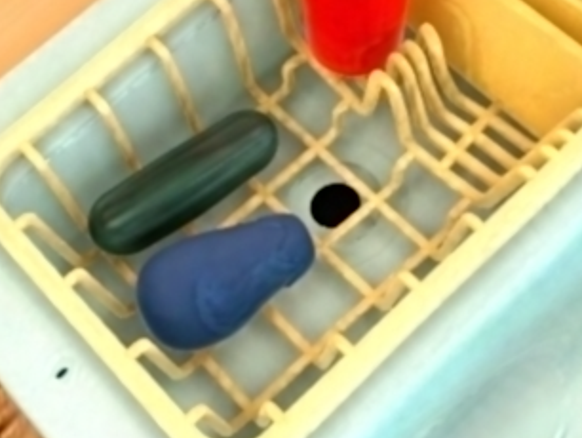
* **the dark green cucumber_width (inches):** 1
* **true length of the dark green cucumber (inches):** 3
